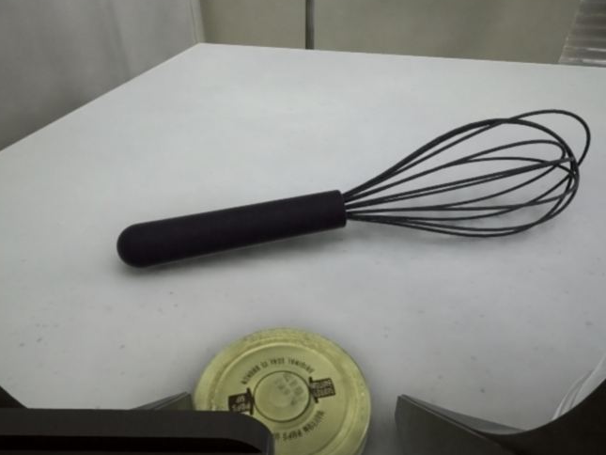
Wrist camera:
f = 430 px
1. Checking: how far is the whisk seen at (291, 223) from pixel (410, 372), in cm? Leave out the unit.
9.3
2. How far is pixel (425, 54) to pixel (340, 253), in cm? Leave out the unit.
82.1
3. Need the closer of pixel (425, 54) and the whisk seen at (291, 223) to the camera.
whisk seen at (291, 223)
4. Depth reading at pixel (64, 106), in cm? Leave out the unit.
66.0
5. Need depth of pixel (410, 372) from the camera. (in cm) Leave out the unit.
17.9
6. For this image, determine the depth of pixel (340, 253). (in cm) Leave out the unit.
24.3
